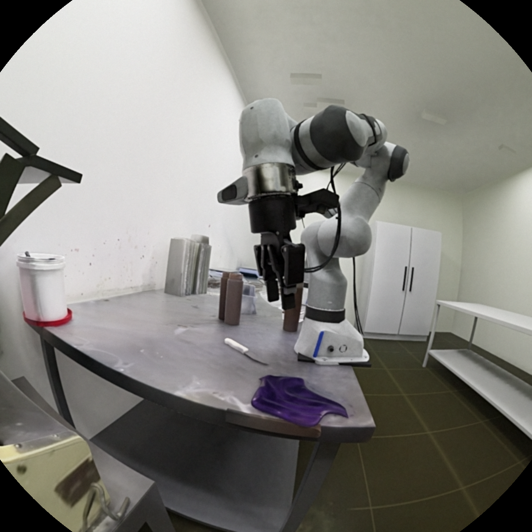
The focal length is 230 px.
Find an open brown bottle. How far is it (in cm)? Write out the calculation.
Location: (231, 318)
Edge pixels: (231, 325), (236, 273)
Apparent size = √((236 − 231)² + (325 − 273)²) = 52 px
Actual size ≈ 19.1 cm
Distance = focal length × actual size ÷ apparent size = 230 × 19.1 ÷ 52 = 84.5 cm
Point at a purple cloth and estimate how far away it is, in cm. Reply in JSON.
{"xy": [281, 391], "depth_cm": 38.6}
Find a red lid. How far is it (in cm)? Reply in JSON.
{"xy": [27, 320], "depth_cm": 37.9}
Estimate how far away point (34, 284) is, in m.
0.39
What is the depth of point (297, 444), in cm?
88.6
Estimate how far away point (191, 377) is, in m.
0.41
